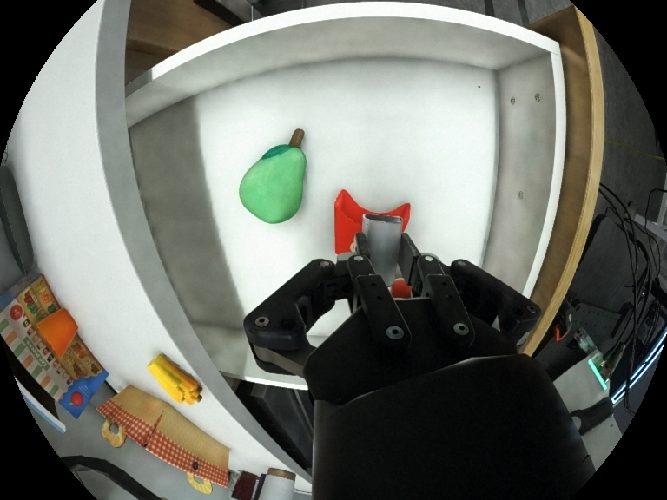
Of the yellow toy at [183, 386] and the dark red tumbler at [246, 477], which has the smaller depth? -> The yellow toy.
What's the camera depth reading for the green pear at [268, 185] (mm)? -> 199 millimeters.
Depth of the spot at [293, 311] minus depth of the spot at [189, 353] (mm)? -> -92 millimeters.
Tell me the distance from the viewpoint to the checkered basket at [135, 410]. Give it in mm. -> 237 millimeters.
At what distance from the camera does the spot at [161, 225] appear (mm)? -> 299 millimeters.
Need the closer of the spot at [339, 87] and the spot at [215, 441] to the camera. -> The spot at [339, 87].
